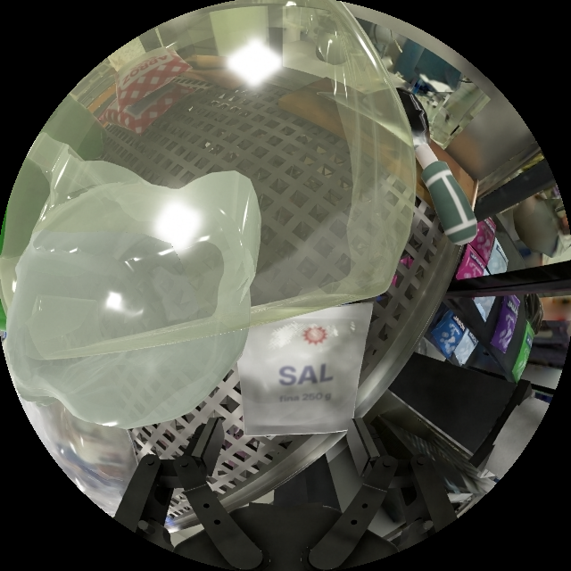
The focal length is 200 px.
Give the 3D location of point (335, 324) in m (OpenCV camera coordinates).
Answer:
(0.034, 0.027, 0.133)

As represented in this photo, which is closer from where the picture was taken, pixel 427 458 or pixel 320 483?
pixel 427 458

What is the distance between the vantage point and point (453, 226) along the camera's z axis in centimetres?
12.3

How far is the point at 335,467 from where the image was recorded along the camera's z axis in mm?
867

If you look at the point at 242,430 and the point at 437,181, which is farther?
the point at 242,430

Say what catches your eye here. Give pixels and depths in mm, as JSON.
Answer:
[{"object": "purple bag", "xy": [510, 302], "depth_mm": 422}, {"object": "blue soap powder bag", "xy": [455, 330], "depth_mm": 815}, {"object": "green white handle", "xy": [439, 173], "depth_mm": 117}]

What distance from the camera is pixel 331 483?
41.5 centimetres

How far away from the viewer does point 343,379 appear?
11.8cm

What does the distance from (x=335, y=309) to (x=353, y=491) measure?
1211 millimetres

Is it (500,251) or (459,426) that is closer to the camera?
(459,426)

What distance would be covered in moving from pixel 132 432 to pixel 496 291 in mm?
674

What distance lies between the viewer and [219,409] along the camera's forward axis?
0.146 metres

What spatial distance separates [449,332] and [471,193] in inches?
39.93

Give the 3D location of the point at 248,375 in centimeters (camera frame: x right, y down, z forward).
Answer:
(-2.4, 5.8, 11.8)

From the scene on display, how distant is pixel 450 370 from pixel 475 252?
42.4 cm

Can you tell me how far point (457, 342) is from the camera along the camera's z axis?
816 millimetres

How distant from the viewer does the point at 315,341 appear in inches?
4.87

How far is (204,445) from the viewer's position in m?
0.078
